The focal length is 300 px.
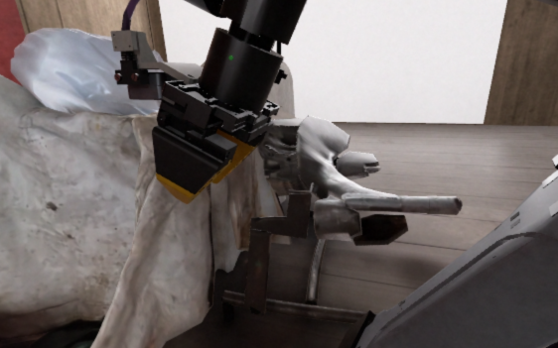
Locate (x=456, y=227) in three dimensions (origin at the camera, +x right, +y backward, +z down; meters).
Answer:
(0.462, -0.816, 0.139)

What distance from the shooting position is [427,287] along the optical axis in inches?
8.75

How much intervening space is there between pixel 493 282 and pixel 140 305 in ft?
1.129

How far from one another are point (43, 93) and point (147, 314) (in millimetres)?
301

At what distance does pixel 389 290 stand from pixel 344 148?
11.73 inches

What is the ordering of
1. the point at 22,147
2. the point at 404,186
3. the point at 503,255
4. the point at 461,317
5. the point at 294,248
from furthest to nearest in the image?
the point at 404,186
the point at 294,248
the point at 22,147
the point at 461,317
the point at 503,255

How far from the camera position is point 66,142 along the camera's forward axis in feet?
1.241

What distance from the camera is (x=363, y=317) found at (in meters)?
0.298

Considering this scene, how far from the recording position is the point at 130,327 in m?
0.354

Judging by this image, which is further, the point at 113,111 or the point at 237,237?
the point at 237,237

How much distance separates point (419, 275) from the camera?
2.115 feet

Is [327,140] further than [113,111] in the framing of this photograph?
Yes

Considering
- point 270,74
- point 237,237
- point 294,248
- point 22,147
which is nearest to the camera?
point 270,74

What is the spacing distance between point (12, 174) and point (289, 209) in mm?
402

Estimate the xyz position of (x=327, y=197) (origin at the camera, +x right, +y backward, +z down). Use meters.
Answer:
(0.074, -0.476, 0.037)

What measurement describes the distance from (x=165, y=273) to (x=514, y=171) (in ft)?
4.344

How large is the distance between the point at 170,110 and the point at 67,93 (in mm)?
240

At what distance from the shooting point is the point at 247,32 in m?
0.215

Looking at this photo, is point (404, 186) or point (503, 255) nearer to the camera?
point (503, 255)

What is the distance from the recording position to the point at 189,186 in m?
0.230

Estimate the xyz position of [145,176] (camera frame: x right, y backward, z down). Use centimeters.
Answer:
(-15.5, -34.5, 0.3)

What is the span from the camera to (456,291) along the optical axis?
0.619ft

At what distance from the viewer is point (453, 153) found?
4.646 ft
